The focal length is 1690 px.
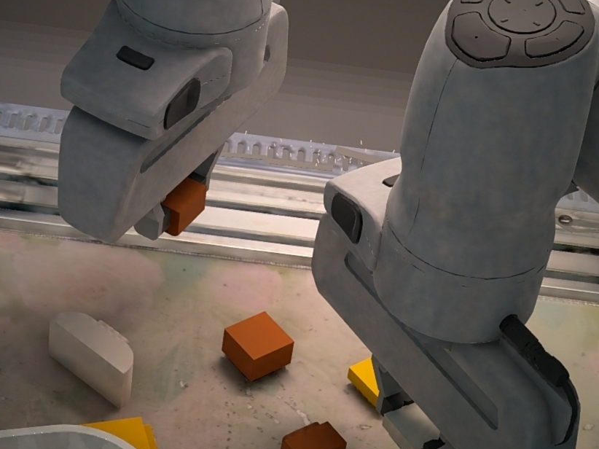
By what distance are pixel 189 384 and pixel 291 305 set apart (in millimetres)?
102

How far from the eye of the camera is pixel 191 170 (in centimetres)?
101.9

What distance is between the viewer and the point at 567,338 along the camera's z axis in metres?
1.121

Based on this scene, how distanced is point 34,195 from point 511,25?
1.564 ft

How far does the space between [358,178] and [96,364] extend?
8.33 inches

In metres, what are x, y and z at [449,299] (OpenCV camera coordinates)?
(0.076, 0.038, 0.853)

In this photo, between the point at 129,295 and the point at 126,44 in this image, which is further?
the point at 129,295

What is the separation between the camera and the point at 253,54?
0.958 metres

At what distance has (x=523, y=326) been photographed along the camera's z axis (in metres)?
0.863

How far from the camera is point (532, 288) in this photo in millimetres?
866

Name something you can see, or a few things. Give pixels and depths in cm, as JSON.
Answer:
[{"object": "white toy brick", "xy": [105, 354], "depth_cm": 101.4}]

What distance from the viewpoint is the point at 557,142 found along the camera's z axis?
79.7cm

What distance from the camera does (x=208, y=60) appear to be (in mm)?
929

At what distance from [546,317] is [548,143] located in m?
0.358

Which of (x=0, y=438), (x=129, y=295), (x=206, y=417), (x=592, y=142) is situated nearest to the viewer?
(x=592, y=142)

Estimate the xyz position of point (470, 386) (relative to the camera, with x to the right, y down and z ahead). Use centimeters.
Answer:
(9.0, 8.5, 88.9)

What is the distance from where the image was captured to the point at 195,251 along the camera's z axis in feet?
3.781

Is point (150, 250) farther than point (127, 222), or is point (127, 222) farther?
point (150, 250)
